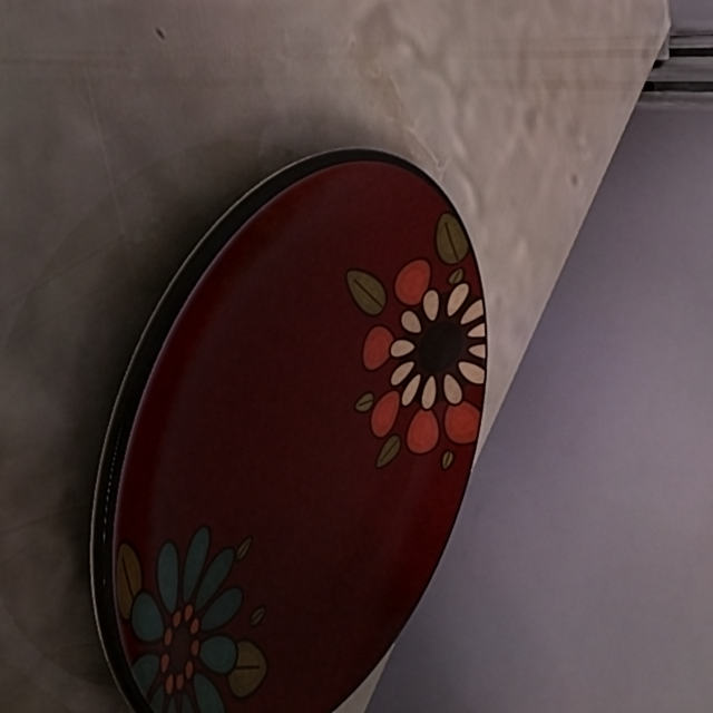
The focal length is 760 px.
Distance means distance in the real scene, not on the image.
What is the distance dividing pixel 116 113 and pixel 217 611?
0.119 metres

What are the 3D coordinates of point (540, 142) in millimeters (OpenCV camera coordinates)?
(76, -88, 313)

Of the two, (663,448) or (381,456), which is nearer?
(381,456)

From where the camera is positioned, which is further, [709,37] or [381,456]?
[709,37]

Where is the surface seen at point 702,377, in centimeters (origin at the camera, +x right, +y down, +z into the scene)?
(17.8, 1.1, 39.0)

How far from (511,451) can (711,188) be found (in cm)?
20.1

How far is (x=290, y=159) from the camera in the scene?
18.9 centimetres

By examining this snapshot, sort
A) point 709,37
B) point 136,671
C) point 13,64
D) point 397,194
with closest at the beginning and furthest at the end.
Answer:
point 13,64
point 136,671
point 397,194
point 709,37

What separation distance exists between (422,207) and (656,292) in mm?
262

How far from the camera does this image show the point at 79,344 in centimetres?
15.0

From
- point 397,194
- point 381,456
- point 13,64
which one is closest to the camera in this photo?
point 13,64

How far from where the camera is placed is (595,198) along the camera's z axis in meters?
0.480

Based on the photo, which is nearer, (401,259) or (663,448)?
(401,259)

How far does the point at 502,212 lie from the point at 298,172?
0.154 meters

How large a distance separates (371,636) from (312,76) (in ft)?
0.548

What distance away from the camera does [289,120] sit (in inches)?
7.32

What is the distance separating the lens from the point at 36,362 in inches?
5.61

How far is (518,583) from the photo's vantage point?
1.212 feet

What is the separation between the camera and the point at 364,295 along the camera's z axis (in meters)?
0.217

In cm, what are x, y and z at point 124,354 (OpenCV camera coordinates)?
(-4.9, 0.0, 15.9)

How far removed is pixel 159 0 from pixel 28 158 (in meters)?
0.043

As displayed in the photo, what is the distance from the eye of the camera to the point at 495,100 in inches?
10.73

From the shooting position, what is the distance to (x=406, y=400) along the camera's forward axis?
0.249 metres
